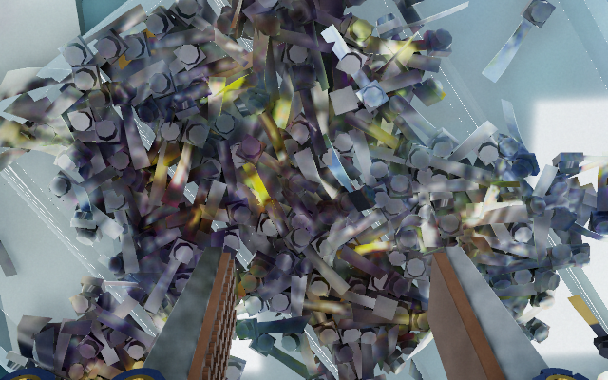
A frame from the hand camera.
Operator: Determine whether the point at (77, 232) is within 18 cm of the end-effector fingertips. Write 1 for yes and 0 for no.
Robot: 1
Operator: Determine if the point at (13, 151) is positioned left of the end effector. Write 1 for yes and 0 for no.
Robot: 1
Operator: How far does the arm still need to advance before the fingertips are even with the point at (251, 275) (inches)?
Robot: 1.9 in
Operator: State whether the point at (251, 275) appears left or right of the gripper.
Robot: left
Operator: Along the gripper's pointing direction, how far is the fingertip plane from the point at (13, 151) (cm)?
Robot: 4.7 cm
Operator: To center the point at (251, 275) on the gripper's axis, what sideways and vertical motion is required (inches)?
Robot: 1.0 in left, 0.9 in down
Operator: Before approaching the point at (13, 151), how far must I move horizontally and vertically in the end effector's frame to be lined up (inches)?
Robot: 4.0 in left, 0.8 in up
